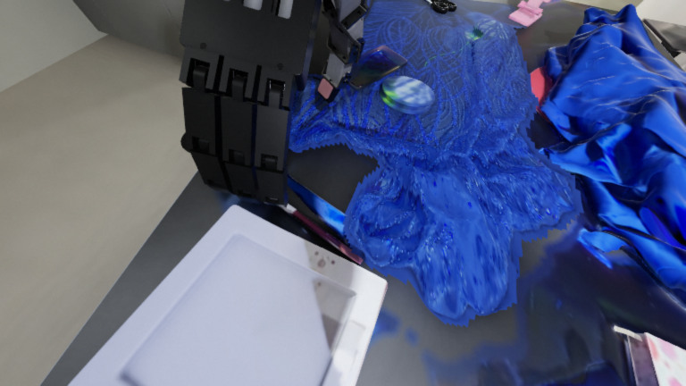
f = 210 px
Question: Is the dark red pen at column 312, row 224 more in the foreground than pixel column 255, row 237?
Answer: nope

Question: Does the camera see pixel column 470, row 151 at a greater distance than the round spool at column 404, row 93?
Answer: nope

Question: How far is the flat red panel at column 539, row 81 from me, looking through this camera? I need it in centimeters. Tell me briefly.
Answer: 50.4 cm.

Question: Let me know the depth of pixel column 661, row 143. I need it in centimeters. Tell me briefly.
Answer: 32.0 cm.

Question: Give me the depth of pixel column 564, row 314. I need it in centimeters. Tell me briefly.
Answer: Looks like 26.9 cm.

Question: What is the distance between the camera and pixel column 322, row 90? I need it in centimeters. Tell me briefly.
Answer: It's roughly 30.9 cm from the lens.

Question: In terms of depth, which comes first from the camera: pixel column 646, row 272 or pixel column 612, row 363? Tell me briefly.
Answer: Pixel column 612, row 363.

